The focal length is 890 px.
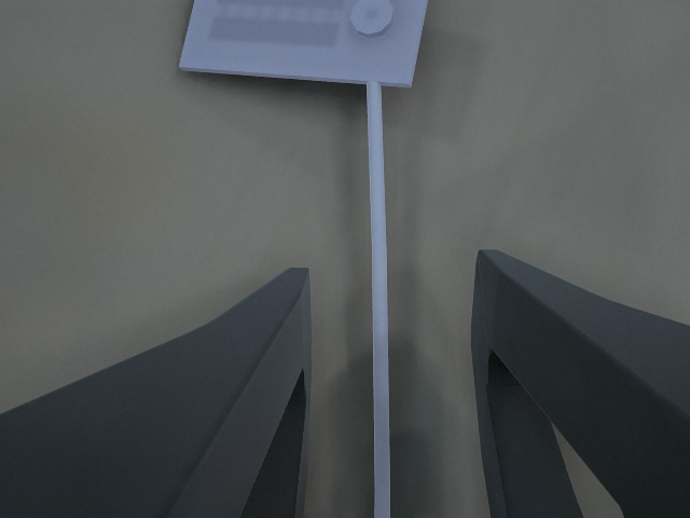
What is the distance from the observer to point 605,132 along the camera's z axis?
0.463 feet

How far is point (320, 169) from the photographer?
13.9 centimetres

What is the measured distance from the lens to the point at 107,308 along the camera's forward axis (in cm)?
13.2

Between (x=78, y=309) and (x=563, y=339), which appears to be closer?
(x=563, y=339)

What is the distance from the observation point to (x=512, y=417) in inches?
4.01

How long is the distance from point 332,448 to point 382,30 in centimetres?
6.1

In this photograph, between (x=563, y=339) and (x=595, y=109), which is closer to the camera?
(x=563, y=339)

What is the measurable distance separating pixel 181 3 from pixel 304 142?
33 mm

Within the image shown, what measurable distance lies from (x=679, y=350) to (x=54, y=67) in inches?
4.55

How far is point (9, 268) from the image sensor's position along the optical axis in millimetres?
134

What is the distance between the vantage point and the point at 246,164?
14.0cm

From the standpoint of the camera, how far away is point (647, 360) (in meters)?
0.060

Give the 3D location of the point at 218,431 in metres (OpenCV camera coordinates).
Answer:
(-0.008, 0.011, 0.055)

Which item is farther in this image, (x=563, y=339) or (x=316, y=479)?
(x=316, y=479)

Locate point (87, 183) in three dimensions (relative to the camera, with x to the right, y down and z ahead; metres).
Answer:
(-0.040, -0.012, 0.139)

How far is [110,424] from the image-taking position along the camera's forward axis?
2.19 inches

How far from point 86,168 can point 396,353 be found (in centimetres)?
5.6
